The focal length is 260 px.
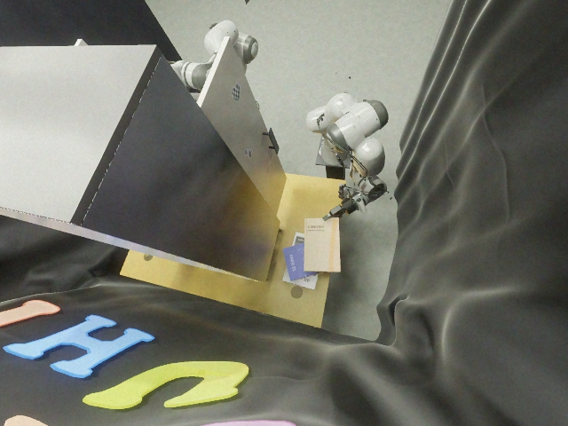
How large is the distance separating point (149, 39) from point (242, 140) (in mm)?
1649

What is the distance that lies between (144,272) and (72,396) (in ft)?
2.92

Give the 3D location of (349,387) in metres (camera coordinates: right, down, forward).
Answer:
(0.154, 0.412, 0.615)

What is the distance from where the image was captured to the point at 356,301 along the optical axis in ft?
6.34

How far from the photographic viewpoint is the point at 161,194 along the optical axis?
0.50 metres

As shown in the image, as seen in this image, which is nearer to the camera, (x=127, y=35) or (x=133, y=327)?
(x=133, y=327)

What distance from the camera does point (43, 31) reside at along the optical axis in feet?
4.16

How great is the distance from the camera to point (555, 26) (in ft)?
1.74

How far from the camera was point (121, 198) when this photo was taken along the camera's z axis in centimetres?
41.1

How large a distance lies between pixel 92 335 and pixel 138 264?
0.57m

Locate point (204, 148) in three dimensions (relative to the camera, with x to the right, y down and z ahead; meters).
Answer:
(-0.184, -0.149, 0.604)

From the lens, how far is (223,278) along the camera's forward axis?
4.657 feet

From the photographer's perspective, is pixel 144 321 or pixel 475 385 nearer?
pixel 475 385

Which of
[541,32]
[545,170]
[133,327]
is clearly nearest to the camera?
[545,170]

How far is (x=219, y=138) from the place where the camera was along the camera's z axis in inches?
25.99

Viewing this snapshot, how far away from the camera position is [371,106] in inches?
34.30

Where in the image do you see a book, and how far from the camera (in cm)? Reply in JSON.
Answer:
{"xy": [298, 267], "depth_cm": 128.7}

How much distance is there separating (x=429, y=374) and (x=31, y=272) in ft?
6.19
